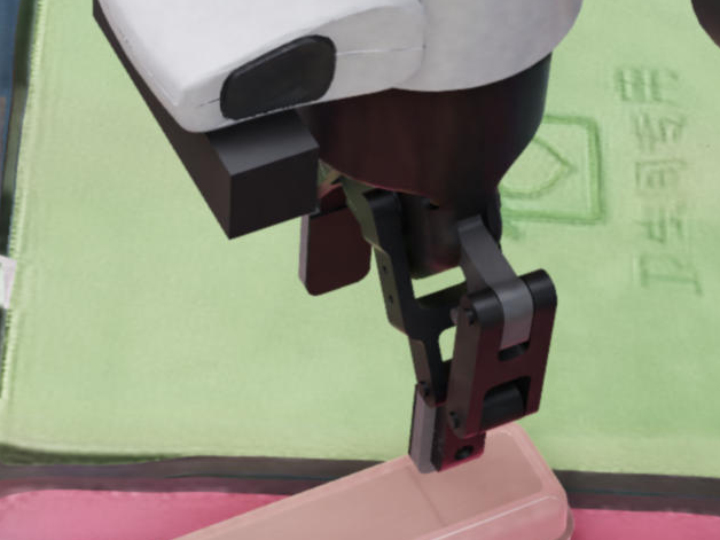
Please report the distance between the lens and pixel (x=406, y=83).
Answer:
Around 85.2 cm.
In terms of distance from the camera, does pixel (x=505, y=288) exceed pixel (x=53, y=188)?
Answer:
Nope.
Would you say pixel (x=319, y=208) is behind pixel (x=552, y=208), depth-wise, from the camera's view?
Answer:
Nope.
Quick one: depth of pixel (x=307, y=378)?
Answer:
Around 114.0 cm.
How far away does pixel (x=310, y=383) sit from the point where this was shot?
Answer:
Around 113.9 cm.
